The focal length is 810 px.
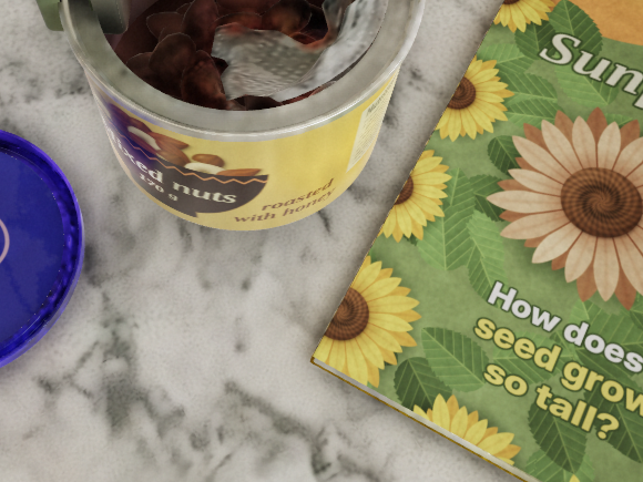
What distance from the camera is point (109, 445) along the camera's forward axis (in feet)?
0.785

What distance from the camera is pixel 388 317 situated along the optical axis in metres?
0.249

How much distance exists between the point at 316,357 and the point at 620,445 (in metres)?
0.087

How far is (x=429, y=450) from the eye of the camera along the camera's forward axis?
24.7 cm

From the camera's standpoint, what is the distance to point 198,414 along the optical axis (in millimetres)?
245

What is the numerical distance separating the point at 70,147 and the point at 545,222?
0.160 metres

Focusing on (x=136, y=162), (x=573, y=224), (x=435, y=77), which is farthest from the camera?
(x=435, y=77)

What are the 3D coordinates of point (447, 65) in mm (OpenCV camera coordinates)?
(45, -63, 293)

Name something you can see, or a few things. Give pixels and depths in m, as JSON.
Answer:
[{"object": "green magazine", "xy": [522, 286], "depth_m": 0.255}]

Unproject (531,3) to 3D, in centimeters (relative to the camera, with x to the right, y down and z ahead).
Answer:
(7.5, -8.5, 29.4)

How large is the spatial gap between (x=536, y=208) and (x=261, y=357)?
99 mm

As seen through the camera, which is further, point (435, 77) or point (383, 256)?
point (435, 77)

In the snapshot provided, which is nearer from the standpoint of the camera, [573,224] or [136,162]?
[136,162]

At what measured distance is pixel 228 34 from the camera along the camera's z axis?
21.9 cm

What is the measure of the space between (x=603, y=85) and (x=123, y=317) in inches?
7.02

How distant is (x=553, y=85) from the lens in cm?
28.2

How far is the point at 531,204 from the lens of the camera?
10.44 inches

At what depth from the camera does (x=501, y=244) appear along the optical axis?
0.853ft
